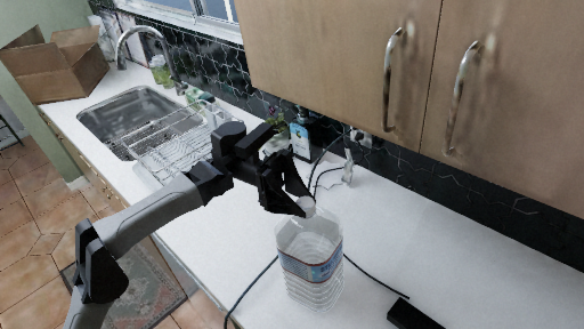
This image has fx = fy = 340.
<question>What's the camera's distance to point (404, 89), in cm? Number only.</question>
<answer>53.0</answer>
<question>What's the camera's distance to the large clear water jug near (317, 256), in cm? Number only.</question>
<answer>67.5</answer>
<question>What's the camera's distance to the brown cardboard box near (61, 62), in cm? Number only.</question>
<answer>177.6</answer>
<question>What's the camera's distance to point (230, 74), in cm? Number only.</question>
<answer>151.3</answer>
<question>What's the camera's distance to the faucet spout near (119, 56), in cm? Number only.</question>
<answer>152.1</answer>
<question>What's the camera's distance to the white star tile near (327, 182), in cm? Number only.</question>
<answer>115.6</answer>
